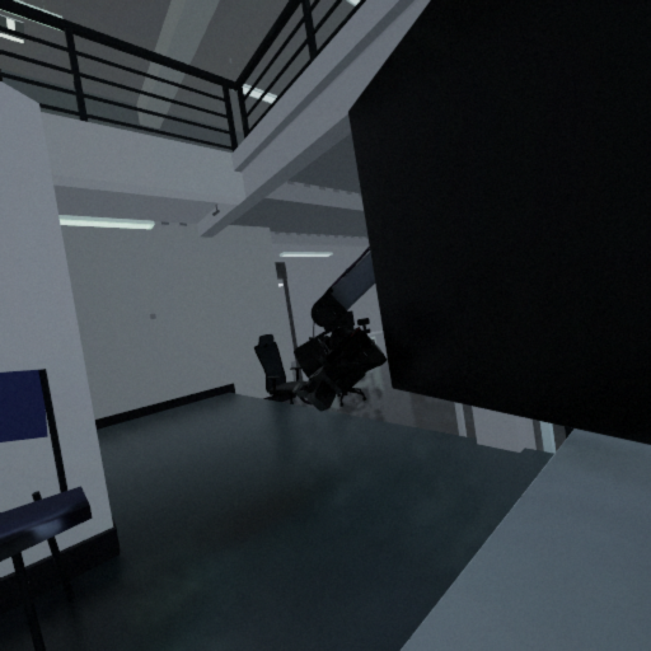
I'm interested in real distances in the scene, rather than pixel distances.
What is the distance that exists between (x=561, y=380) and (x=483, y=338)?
0.087 m

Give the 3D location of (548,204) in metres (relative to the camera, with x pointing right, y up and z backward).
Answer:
(0.197, 0.107, -0.290)

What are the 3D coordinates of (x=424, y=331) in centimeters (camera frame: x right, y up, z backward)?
(13.8, -0.8, -46.2)

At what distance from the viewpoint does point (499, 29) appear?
30.5 centimetres

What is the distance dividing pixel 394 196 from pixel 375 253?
0.313 feet

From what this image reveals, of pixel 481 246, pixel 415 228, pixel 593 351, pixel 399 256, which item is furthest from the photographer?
pixel 399 256

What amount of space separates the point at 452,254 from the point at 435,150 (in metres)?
0.126

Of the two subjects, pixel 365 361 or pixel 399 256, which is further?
pixel 365 361

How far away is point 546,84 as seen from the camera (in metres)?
0.277

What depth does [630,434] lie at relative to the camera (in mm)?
263

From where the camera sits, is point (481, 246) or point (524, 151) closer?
point (524, 151)

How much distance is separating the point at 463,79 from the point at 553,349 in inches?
11.45

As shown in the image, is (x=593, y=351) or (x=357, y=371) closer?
(x=593, y=351)

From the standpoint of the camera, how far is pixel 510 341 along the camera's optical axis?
34.5 cm

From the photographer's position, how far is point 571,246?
0.916 ft

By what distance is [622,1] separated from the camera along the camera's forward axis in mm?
227

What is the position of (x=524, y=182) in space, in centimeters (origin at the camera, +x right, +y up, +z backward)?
(18.5, 13.3, -30.6)

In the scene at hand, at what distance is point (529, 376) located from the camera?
0.332 meters

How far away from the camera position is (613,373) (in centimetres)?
26.7

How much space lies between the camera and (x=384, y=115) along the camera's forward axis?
18.28 inches

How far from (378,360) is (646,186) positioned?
0.349 m

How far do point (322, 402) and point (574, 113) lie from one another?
19.27 inches

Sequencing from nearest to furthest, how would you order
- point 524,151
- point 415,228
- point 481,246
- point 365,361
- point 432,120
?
point 524,151, point 481,246, point 432,120, point 415,228, point 365,361
